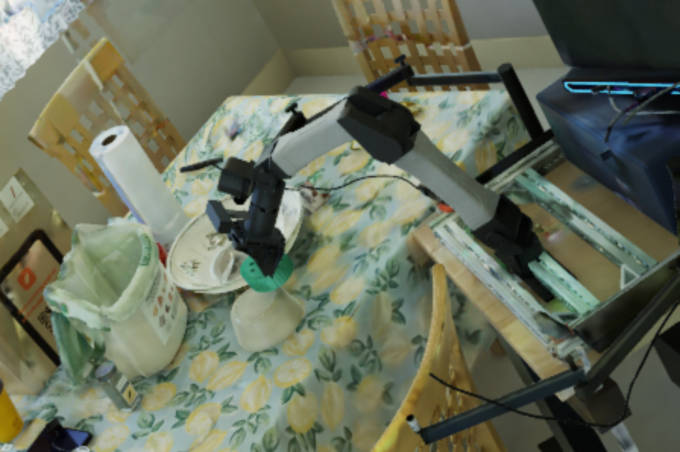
How far is the compost bin at (122, 302) from where the picture was taken? [m] Leave out the unit. 2.80
Can you estimate how wide the compost bin at (122, 302) actually is? [m] Leave out the unit. 0.27
need distance the paper bag at (3, 335) to the compost bin at (122, 302)
[m] Leave out the unit. 0.38
